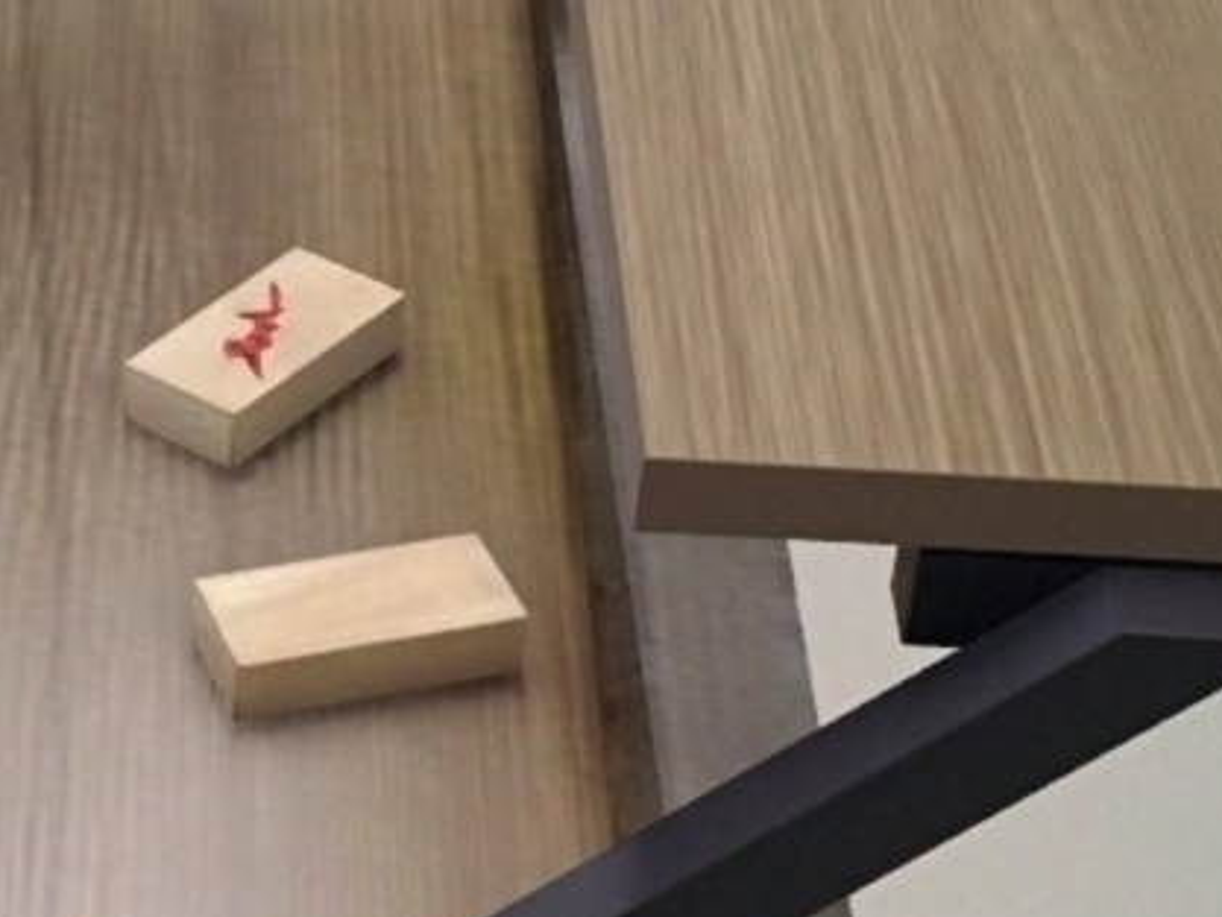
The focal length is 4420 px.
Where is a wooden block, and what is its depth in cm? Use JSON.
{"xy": [341, 332], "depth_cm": 95.3}
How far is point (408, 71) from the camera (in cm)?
107.7
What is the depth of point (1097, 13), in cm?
85.4
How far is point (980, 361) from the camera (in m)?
0.75
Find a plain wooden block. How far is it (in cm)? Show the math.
Position in the image: (250, 631)
Edges: (202, 652), (518, 599)
Size in the image = sqrt((518 - 202)^2 + (652 - 599)^2) = 320 px
Real size ≈ 6.4 cm
Distance from the camera = focal length * real size / size in the image = 4420 * 6.4 / 320 = 88.4 cm
